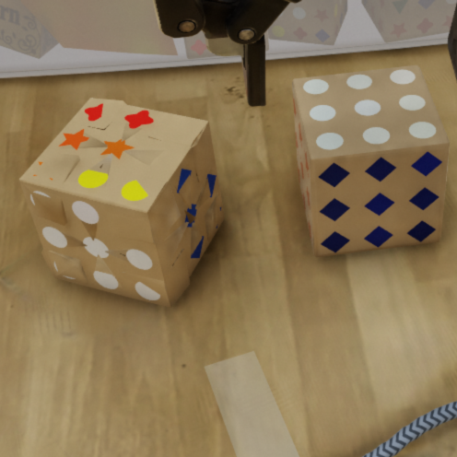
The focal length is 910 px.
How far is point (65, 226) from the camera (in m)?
0.355
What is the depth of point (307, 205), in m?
0.389
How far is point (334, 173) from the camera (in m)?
0.355
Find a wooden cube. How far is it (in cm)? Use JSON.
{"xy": [155, 218], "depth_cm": 33.8}
